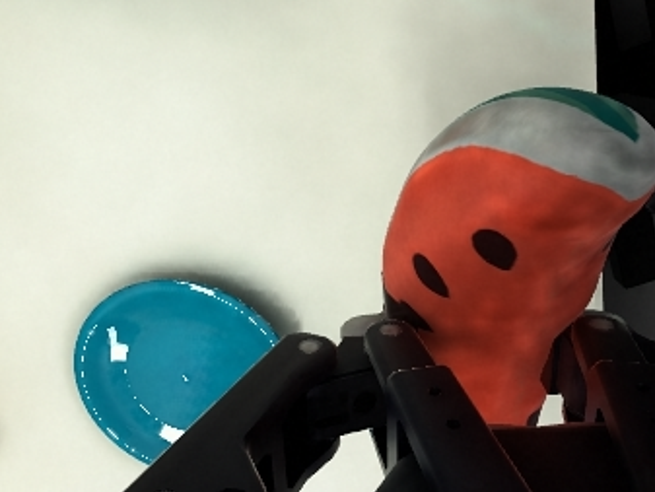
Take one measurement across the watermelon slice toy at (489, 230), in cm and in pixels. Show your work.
True size ≈ 4.8 cm
Opposite edges: (402, 187), (596, 284)
Size in pixels = √((596 - 402)² + (284 - 187)²) = 217 px
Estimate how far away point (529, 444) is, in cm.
9.3
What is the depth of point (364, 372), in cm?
11.9
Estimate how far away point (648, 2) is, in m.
0.805
